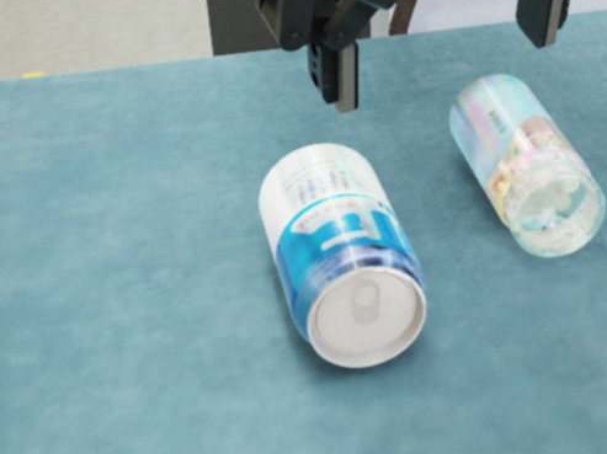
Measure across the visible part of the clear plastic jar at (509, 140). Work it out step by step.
True span: about 5.3 cm
Opposite edges: (471, 167), (548, 114)
Span in the image = sqrt((548 - 471)^2 + (167 - 114)^2) = 93 px
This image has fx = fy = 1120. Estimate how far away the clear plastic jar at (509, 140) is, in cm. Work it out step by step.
Distance from the camera = focal length * true span / span in the image = 1120 * 5.3 / 93 = 63.8 cm
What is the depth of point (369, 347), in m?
0.517
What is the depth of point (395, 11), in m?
1.048
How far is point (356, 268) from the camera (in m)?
0.493
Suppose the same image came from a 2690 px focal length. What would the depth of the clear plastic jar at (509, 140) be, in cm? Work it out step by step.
Distance from the camera = focal length * true span / span in the image = 2690 * 5.3 / 93 = 153.3 cm
